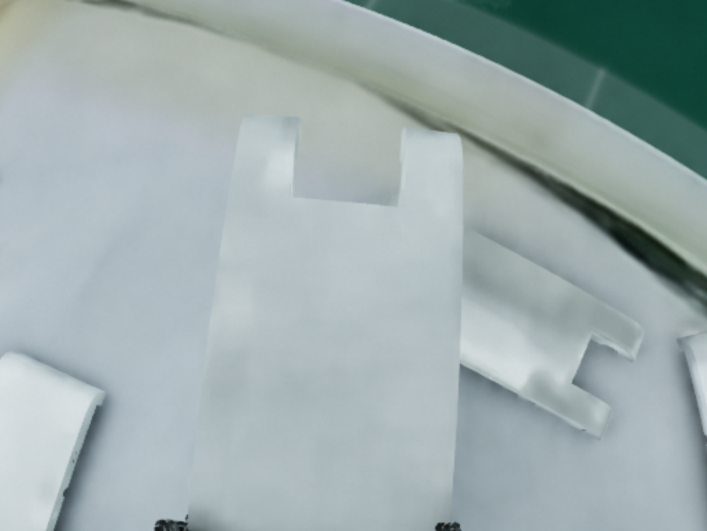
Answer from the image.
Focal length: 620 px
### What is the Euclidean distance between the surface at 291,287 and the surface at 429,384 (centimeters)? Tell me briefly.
Just about 2.7 cm.

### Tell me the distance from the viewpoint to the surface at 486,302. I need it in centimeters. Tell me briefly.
About 19.9 cm from the camera.

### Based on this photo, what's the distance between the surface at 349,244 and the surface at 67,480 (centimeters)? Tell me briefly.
Close to 14.9 cm.

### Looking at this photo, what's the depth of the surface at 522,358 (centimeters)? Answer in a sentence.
Its depth is about 19.4 cm.

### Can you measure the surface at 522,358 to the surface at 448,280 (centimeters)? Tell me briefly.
approx 10.4 cm

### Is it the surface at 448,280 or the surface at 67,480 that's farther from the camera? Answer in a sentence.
That would be the surface at 67,480.

